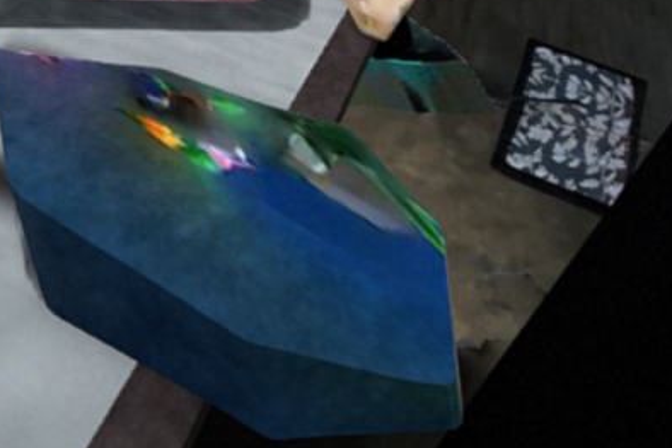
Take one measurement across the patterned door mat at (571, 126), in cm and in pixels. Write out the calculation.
Actual span ≈ 32.3 cm
Opposite edges: (508, 102), (635, 150)
Span in the image = √((635 − 508)² + (150 − 102)²) = 136 px
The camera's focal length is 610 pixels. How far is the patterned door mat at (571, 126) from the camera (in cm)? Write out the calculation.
Depth = focal length × actual span ÷ span in the image = 610 × 32.3 ÷ 136 = 144.9 cm
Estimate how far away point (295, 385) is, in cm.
31.5
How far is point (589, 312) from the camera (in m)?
0.238
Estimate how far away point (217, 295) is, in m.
0.309
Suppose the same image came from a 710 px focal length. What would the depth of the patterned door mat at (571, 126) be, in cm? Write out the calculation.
Depth = focal length × actual span ÷ span in the image = 710 × 32.3 ÷ 136 = 168.6 cm
